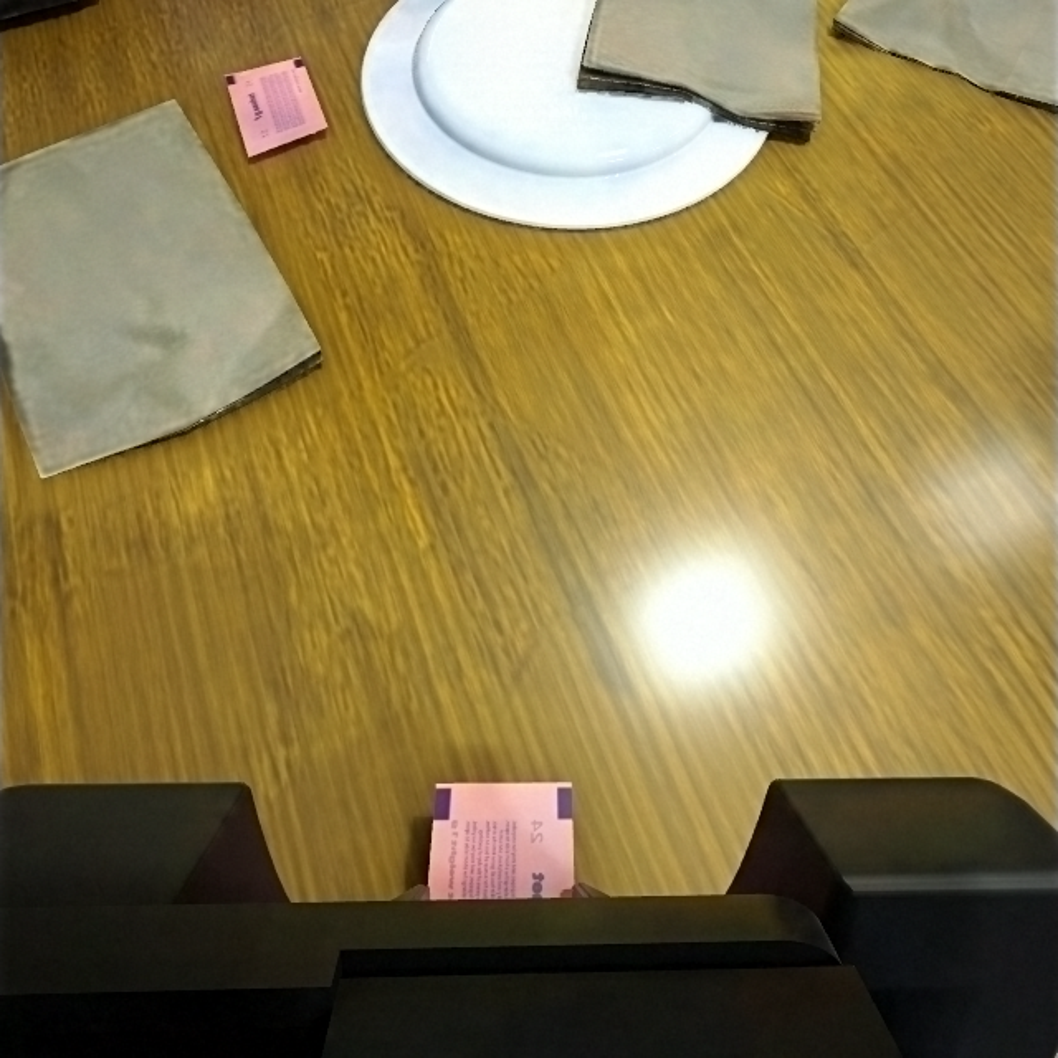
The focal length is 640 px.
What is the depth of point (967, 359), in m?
0.241
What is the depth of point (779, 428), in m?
0.229
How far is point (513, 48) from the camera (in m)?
0.284
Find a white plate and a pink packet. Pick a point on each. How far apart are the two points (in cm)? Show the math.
White plate: at (445, 93), depth ≈ 27.3 cm
Pink packet: at (295, 111), depth ≈ 27.9 cm
Offset across the image ≈ 6.6 cm
Depth offset = 27.9 - 27.3 = 0.6 cm
Total distance = √(offset across the image² + depth offset²) = √(6.6² + 0.6²) = 6.6 cm
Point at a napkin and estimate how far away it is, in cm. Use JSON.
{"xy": [136, 283], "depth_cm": 24.8}
